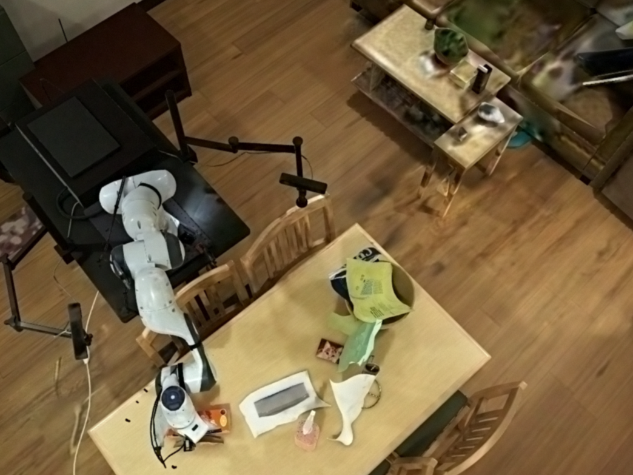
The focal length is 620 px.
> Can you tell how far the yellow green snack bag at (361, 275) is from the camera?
About 217 centimetres.
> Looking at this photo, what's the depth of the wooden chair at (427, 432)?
About 253 centimetres.
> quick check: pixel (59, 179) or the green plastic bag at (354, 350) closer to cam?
The green plastic bag at (354, 350).
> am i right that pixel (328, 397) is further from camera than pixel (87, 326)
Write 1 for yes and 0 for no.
0
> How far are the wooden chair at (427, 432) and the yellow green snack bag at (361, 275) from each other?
About 81 centimetres.
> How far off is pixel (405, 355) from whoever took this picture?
About 234 centimetres.
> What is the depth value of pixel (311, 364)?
About 231 centimetres.
